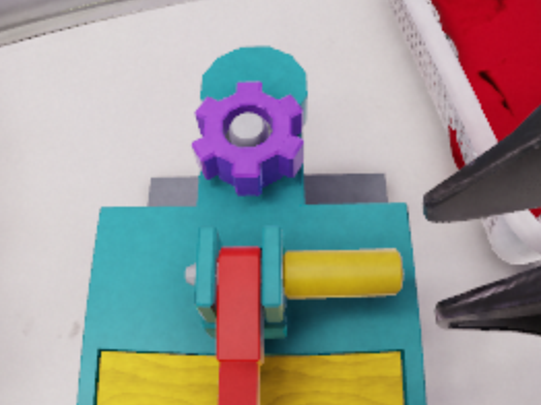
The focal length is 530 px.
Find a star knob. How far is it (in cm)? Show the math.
Pixel: (279, 162)
Endpoints: (247, 83), (247, 195)
Apparent span = 195 - 83 = 112 px
True span ≈ 4.9 cm
Depth = focal length * true span / apparent span = 530 * 4.9 / 112 = 23.2 cm
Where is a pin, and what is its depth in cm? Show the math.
Pixel: (325, 269)
Endpoints: (282, 275), (402, 272)
Apparent span = sqrt((402 - 282)^2 + (275 - 272)^2) = 120 px
True span ≈ 3.9 cm
Depth = focal length * true span / apparent span = 530 * 3.9 / 120 = 17.2 cm
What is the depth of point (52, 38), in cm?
46.9
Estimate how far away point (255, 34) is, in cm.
46.0
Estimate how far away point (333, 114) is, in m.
0.414
